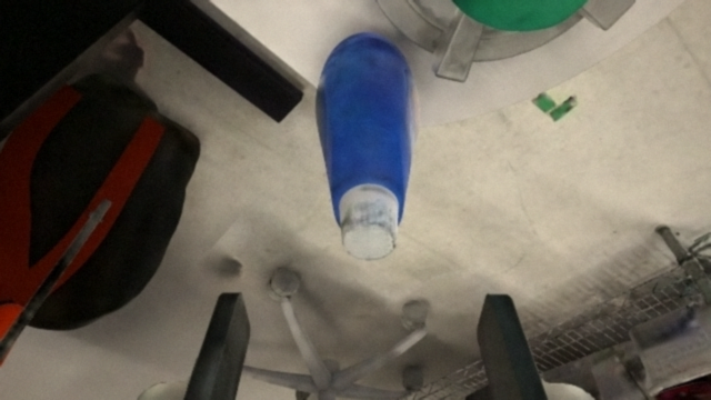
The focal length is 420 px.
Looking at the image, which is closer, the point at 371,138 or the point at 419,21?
the point at 371,138

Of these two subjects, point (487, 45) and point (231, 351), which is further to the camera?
point (487, 45)

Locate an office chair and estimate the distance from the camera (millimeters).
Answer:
[321,385], 1127 millimeters

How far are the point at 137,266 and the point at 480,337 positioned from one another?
1.782 feet

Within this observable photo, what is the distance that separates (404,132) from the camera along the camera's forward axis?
0.179 m

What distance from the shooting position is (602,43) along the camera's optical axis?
0.762ft

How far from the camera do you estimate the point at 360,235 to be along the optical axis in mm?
152

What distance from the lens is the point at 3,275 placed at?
0.435 metres

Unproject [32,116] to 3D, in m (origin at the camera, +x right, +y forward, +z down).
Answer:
(-0.425, 0.555, -0.111)

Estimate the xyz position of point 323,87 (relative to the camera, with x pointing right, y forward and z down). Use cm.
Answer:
(-1.5, 19.9, -5.3)

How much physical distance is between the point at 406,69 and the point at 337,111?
0.053 m

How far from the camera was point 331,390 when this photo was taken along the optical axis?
1136 millimetres

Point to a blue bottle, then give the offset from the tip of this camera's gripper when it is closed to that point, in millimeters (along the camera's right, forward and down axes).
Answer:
(348, 95), offset (-7, 45, -76)

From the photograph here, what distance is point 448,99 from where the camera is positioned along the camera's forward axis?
10.06 inches

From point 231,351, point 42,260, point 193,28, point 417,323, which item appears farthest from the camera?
point 417,323

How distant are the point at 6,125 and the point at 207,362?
0.379m

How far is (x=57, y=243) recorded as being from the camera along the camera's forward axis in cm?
49.9

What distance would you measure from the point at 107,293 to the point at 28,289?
0.083 m

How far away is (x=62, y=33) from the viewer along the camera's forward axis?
434mm
